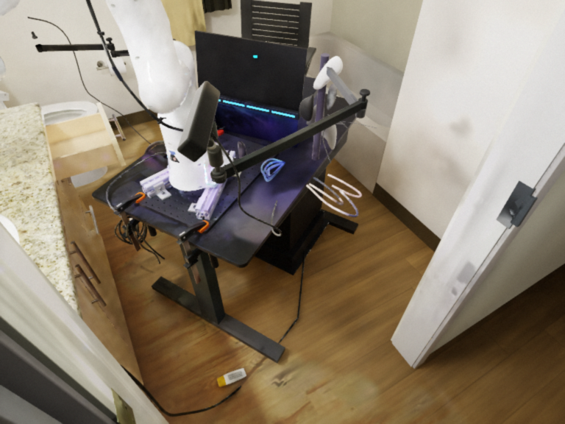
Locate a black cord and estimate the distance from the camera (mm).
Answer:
(205, 409), 1262 mm

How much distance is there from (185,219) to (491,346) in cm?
140.9

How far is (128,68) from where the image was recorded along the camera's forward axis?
97.97 inches

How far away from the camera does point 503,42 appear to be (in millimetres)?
1240

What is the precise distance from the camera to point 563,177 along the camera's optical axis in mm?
840

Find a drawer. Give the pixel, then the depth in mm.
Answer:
(93, 138), 1440 mm

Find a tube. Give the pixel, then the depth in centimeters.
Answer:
(228, 379), 142.5 centimeters

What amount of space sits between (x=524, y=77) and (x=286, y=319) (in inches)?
50.46

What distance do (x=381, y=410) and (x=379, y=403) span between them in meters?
0.026

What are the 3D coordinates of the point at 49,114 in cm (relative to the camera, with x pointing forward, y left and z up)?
(214.6, 140.2, 58.7)

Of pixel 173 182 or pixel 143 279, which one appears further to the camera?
pixel 143 279

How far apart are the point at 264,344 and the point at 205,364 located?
259 millimetres

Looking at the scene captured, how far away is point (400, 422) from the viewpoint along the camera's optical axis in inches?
52.86

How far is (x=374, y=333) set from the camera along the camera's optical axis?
1.588 m

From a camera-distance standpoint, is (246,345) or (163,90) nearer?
(163,90)

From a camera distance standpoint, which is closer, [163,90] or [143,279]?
[163,90]

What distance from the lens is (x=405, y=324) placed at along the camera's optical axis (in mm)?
1406

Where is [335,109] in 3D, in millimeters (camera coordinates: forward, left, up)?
(1561, -234, 450)

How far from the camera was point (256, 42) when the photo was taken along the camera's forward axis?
3.876ft

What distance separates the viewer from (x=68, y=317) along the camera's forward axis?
448mm
